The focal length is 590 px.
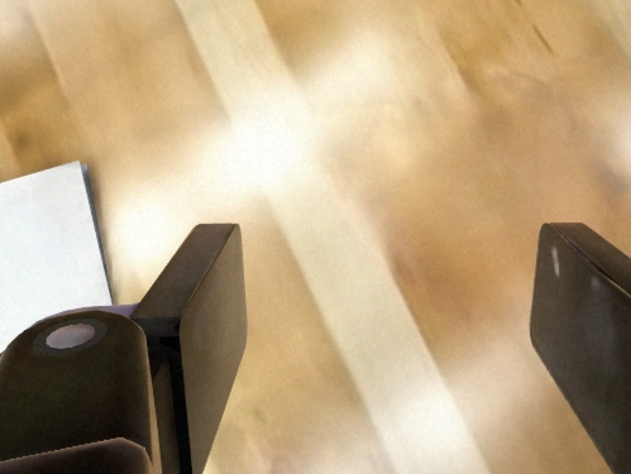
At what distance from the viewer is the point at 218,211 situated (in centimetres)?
20.6

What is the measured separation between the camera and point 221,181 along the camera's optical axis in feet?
0.680

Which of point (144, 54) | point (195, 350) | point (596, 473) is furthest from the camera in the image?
point (144, 54)

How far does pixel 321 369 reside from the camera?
193mm

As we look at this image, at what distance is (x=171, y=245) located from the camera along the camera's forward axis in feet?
0.677

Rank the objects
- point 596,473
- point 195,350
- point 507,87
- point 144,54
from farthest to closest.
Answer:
point 144,54 → point 507,87 → point 596,473 → point 195,350

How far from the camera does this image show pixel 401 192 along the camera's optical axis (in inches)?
7.78

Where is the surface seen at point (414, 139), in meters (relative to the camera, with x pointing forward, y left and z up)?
(0.200, -0.034, 0.033)

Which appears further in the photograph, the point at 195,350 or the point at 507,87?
the point at 507,87

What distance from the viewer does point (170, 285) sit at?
7.0cm

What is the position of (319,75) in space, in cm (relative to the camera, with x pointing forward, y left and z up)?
(20.8, -0.1, 5.7)

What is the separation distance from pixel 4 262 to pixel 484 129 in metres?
0.172

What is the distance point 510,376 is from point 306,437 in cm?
6.8

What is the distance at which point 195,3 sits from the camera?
0.219m

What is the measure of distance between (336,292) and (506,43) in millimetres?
104

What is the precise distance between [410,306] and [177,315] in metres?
0.139

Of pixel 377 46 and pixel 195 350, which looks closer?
pixel 195 350

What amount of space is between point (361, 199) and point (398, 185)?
14 millimetres

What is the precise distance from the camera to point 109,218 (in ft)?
0.692

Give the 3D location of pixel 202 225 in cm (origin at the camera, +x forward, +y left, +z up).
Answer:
(9.2, 1.7, 0.2)

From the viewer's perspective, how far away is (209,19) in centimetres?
21.7

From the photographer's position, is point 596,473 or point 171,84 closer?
point 596,473

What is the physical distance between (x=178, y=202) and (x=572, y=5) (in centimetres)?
15.3
